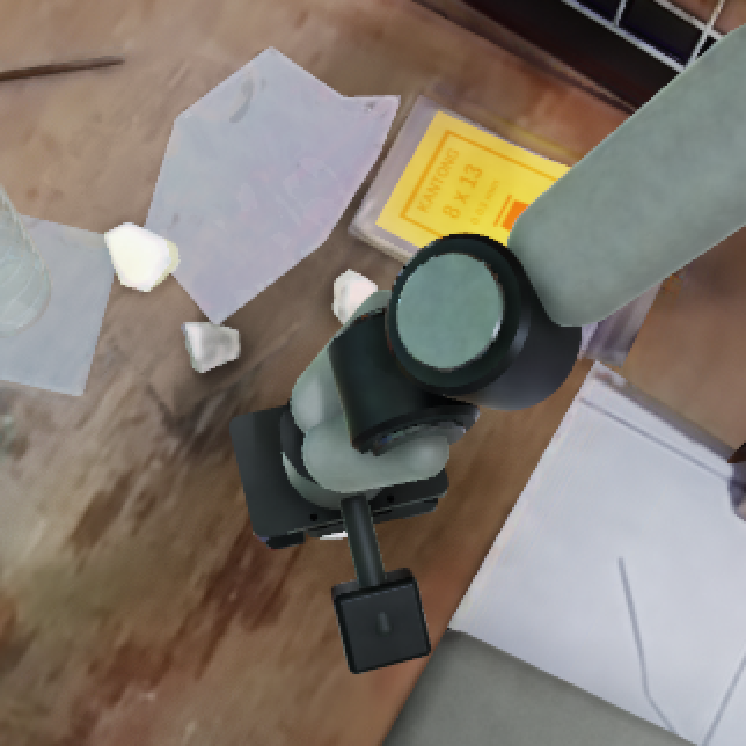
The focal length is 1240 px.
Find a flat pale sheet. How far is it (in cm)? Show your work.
Location: (249, 216)
Endpoints: (171, 241), (356, 97)
Apparent span = sqrt((356 - 171)^2 + (241 - 97)^2) = 234 px
Physical span: about 15.4 cm
Depth = focal length * physical span / apparent span = 1240 * 15.4 / 234 = 81.6 cm
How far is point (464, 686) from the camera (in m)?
1.284
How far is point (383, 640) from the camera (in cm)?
60.3
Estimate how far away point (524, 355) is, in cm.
46.9
